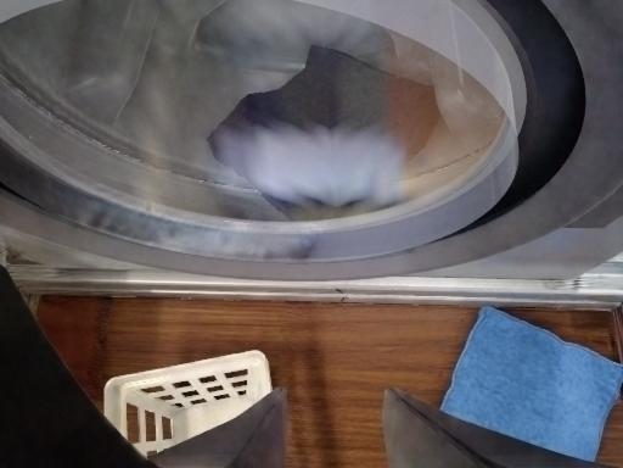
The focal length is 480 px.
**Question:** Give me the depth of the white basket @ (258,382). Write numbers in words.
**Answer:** Thirty-one centimetres

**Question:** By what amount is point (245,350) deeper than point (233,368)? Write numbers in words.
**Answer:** Six centimetres

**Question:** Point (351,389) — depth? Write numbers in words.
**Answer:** Thirty-four centimetres

